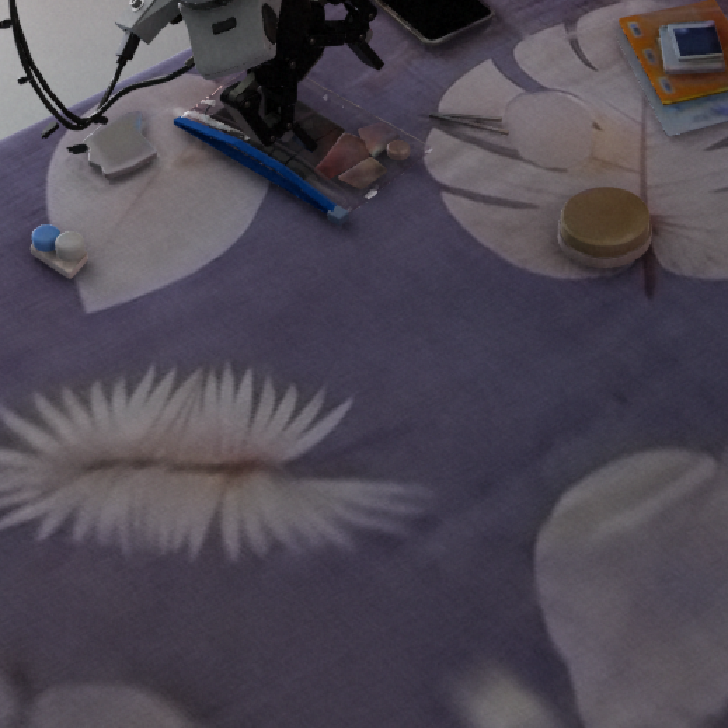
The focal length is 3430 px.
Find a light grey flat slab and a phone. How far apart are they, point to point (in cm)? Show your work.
Light grey flat slab: pixel (110, 156), depth: about 294.4 cm
Phone: pixel (431, 0), depth: about 308.3 cm
Offset in the image plane: about 31.9 cm
Depth offset = 308.3 - 294.4 = 13.9 cm
Distance = sqrt(offset in the image plane^2 + depth offset^2) = sqrt(31.9^2 + 13.9^2) = 34.8 cm
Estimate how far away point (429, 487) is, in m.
2.644
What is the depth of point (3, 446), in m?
2.690
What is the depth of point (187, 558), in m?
2.590
